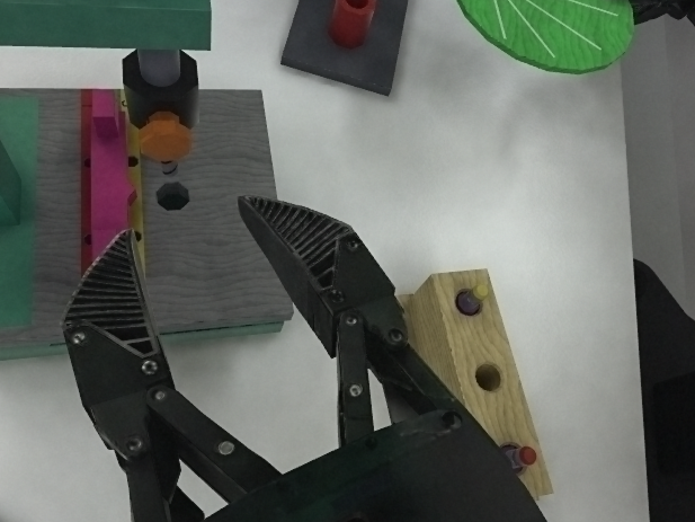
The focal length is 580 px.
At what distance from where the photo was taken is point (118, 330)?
183mm

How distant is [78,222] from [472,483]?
0.280 m

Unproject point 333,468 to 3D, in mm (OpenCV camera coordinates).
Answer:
(-3, 50, 142)

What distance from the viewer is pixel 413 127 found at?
498 millimetres

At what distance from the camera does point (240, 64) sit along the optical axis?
19.11 inches

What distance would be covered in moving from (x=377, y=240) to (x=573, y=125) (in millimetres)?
236

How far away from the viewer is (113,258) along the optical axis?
20.6cm

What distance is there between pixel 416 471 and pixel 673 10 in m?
0.544

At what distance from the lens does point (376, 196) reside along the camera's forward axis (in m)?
0.461

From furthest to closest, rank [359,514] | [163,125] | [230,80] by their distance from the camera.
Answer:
[230,80] → [163,125] → [359,514]

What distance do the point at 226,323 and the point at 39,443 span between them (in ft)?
0.429

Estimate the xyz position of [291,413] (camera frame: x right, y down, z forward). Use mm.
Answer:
(-37, 99, 378)

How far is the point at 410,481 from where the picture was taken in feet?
0.462

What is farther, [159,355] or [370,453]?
[159,355]

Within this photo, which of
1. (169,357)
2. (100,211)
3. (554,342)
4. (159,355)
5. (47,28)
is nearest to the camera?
(159,355)

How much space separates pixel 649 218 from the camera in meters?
1.551

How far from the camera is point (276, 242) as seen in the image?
219 mm

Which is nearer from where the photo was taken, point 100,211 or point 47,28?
point 47,28

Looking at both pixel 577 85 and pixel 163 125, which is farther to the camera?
pixel 577 85

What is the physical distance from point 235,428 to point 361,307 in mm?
209

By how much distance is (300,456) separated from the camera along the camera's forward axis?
1.209 ft

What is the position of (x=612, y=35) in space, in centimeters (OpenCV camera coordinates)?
(19.8, -16.9, 43.9)

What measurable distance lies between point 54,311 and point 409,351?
0.714ft
